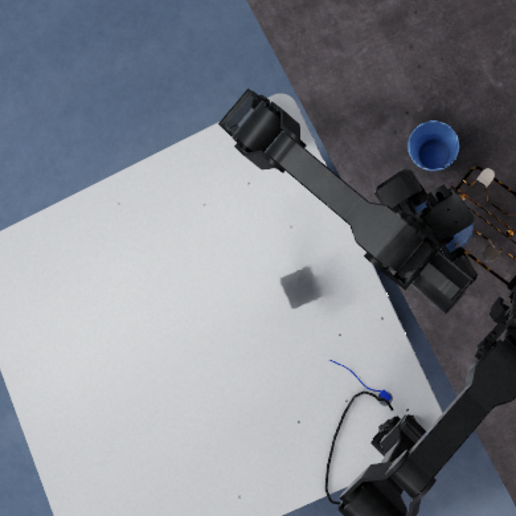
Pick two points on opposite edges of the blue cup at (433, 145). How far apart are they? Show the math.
True size ≈ 8.5 cm
Endpoints: (407, 145), (459, 145)
Size in pixels = 459 - 407 = 52 px
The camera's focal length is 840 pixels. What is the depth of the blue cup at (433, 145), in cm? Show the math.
Depth = focal length * true size / size in pixels = 840 * 8.5 / 52 = 137.3 cm
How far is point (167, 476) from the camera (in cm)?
149.2
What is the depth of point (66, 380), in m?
1.55
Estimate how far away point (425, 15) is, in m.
1.52
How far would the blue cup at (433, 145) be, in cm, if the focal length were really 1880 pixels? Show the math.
Depth = focal length * true size / size in pixels = 1880 * 8.5 / 52 = 307.3 cm
